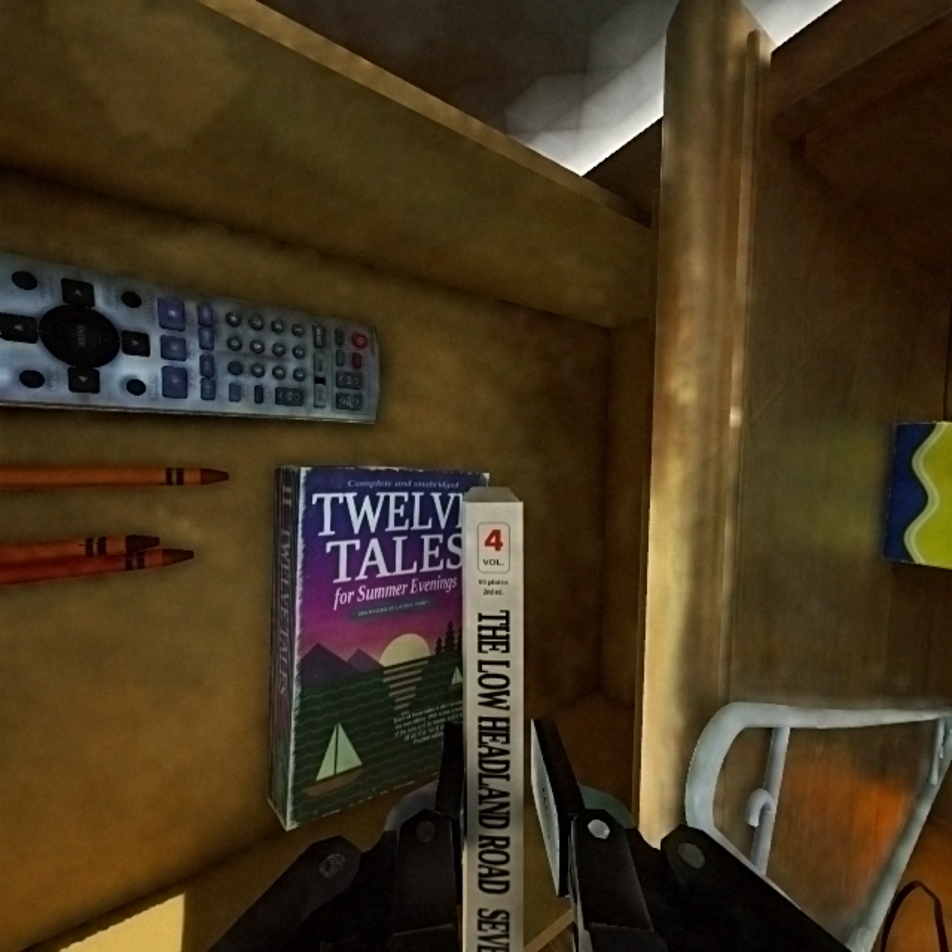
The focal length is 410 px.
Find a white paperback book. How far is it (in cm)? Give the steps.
Pixel: (490, 577)
Edges: (462, 719), (523, 719)
Span in pixels = 523 - 462 = 61 px
Actual span ≈ 1.6 cm
Depth = focal length × actual span / span in pixels = 410 × 1.6 / 61 = 10.8 cm
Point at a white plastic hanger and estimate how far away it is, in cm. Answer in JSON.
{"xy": [765, 798], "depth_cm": 13.9}
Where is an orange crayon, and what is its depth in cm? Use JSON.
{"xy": [124, 546], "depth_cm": 16.9}
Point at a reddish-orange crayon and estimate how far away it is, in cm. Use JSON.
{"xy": [66, 568], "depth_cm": 16.0}
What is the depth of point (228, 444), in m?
0.192
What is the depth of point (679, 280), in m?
0.130
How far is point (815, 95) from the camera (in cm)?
11.9
